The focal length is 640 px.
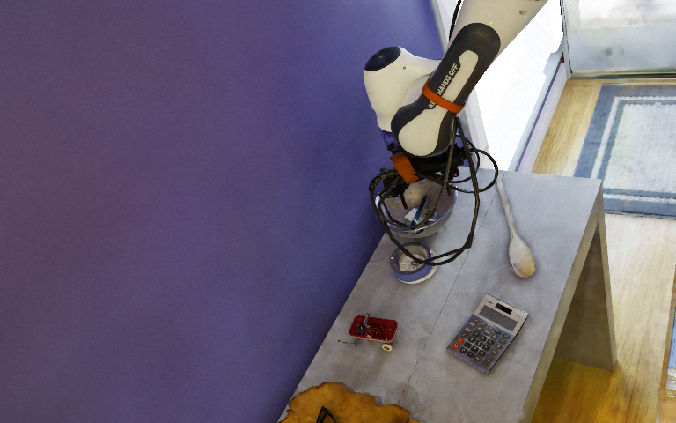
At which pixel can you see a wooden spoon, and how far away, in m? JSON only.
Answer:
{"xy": [521, 263], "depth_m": 1.353}

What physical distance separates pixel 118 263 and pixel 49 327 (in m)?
0.131

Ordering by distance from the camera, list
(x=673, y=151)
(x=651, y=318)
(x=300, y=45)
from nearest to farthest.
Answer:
(x=300, y=45)
(x=651, y=318)
(x=673, y=151)

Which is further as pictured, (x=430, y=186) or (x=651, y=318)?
(x=651, y=318)

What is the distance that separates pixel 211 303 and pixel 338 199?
0.425 m

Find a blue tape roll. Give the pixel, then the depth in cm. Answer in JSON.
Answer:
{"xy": [399, 256], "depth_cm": 146.0}

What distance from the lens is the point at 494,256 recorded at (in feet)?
4.582

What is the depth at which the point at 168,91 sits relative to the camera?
980 mm

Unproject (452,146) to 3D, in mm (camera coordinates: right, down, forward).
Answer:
(178, -100, 995)

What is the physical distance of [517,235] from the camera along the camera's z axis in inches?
55.11

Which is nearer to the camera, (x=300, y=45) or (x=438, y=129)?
(x=438, y=129)

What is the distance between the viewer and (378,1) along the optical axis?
1478 millimetres

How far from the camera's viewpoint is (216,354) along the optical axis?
1138 millimetres

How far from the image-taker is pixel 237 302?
1169 millimetres

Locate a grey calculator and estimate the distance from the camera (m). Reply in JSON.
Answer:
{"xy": [478, 349], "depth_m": 1.235}

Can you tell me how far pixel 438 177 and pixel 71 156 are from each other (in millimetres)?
675

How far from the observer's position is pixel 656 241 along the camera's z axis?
7.136ft

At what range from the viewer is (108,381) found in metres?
0.943

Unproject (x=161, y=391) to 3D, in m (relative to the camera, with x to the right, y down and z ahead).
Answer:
(-0.284, 0.290, 1.034)

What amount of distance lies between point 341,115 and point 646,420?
4.020 ft
